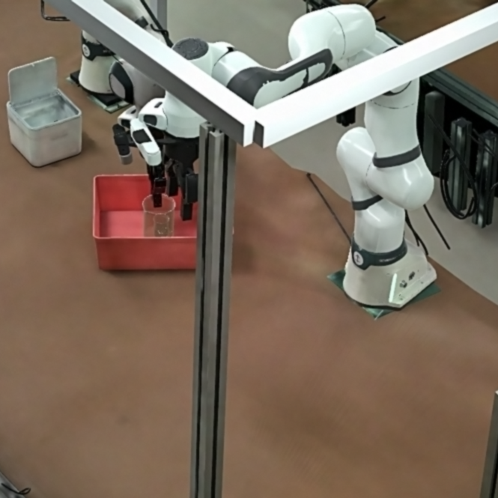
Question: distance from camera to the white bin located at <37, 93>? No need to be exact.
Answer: Close to 4.7 m.

